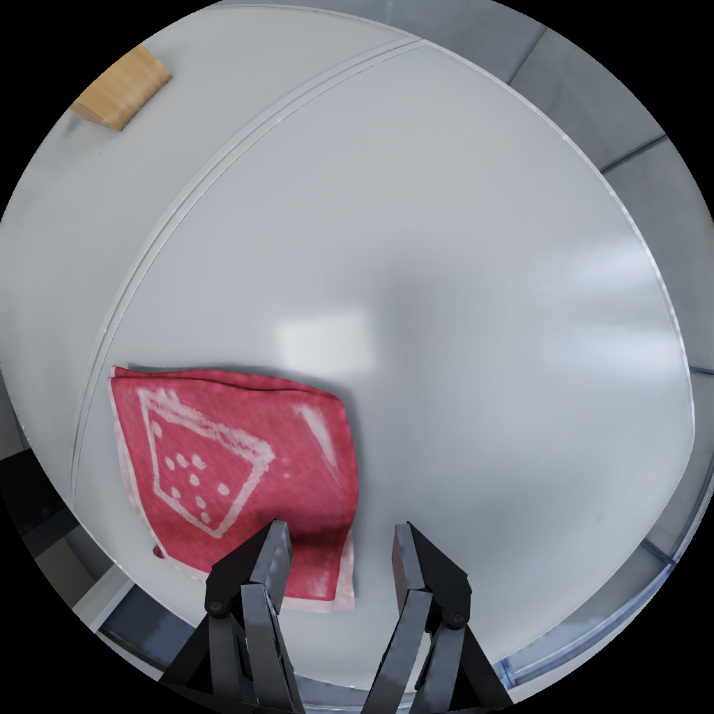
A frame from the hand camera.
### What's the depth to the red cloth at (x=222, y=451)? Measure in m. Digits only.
0.103

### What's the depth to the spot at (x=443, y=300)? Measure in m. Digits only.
0.116

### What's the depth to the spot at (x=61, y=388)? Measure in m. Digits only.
0.122

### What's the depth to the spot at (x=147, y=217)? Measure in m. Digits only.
0.111

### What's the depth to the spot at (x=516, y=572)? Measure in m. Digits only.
0.132

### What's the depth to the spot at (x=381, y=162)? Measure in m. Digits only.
0.110

